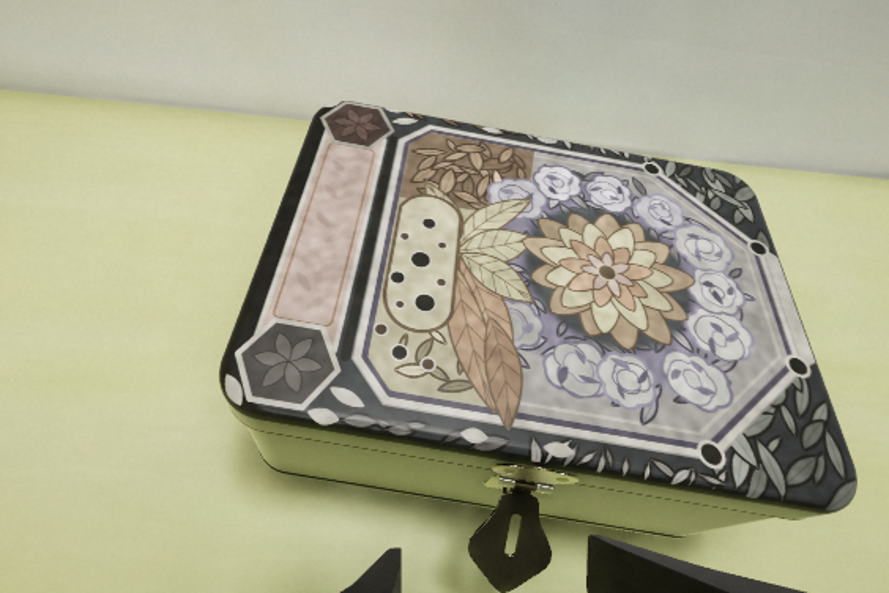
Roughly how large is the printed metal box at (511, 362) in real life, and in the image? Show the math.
Real span: about 16.9 cm
Endpoints: (239, 312), (839, 423)
Span in the image = sqrt((839 - 239)^2 + (423 - 312)^2) = 610 px
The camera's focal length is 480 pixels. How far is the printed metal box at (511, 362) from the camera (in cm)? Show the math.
Depth = focal length * real span / span in the image = 480 * 16.9 / 610 = 13.3 cm
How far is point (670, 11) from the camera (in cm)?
23.9
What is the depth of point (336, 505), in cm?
17.3
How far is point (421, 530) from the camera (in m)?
0.171
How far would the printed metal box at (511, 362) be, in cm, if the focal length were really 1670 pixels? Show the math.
Depth = focal length * real span / span in the image = 1670 * 16.9 / 610 = 46.3 cm
